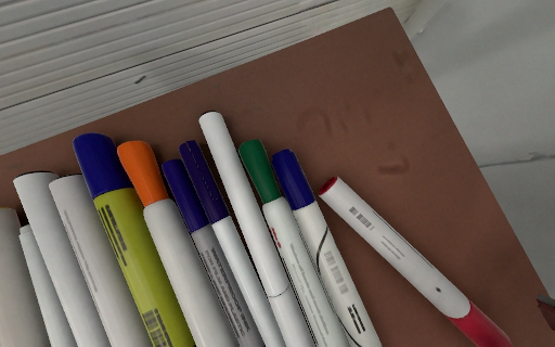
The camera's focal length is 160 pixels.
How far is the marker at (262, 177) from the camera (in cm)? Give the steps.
Physical size ≈ 3.7 cm
Edges: (247, 140), (271, 200)
Apparent size = √((271 - 247)² + (200 - 140)²) = 65 px
Distance = focal length × physical size / apparent size = 160 × 3.7 / 65 = 9.1 cm
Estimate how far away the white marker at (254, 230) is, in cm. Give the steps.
Physical size ≈ 1.3 cm
Edges: (244, 235), (266, 226)
Apparent size = √((266 - 244)² + (235 - 226)²) = 24 px
Distance = focal length × physical size / apparent size = 160 × 1.3 / 24 = 8.7 cm
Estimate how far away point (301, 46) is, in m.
0.119
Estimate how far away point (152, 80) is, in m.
0.317
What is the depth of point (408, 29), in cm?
47.0
